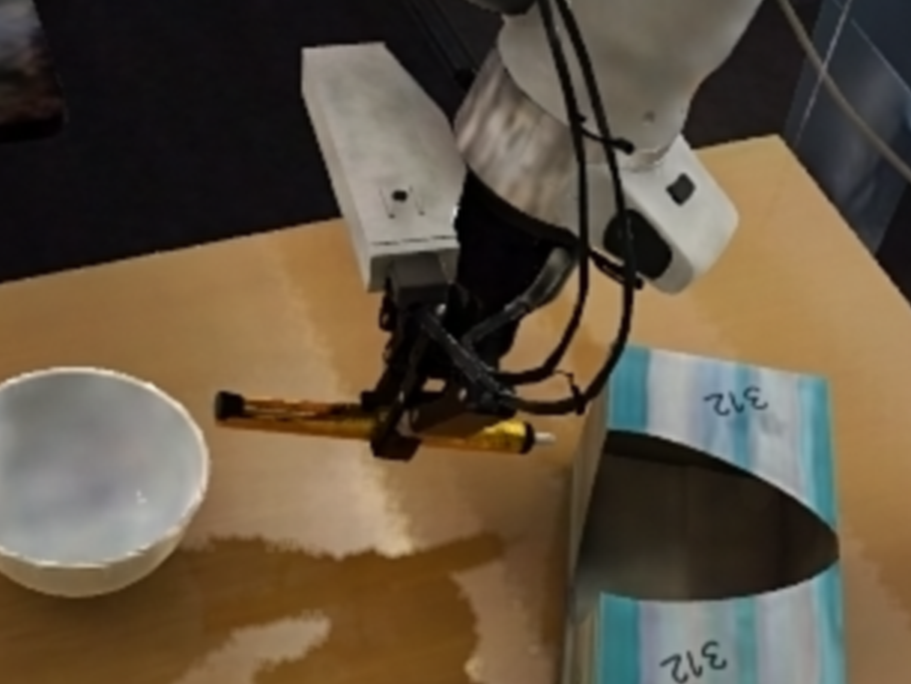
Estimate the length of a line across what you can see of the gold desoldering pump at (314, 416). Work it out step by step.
Physical size ≈ 8.7 cm
Edges: (215, 416), (384, 416)
Size in pixels = 384 − 215 = 169 px
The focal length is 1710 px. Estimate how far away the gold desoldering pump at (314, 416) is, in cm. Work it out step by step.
Depth = focal length × physical size ÷ size in pixels = 1710 × 8.7 ÷ 169 = 88.0 cm
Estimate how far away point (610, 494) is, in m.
0.942
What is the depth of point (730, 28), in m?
0.678
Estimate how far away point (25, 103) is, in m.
1.184
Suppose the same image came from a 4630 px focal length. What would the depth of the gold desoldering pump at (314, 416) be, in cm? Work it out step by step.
Depth = focal length × physical size ÷ size in pixels = 4630 × 8.7 ÷ 169 = 238.3 cm
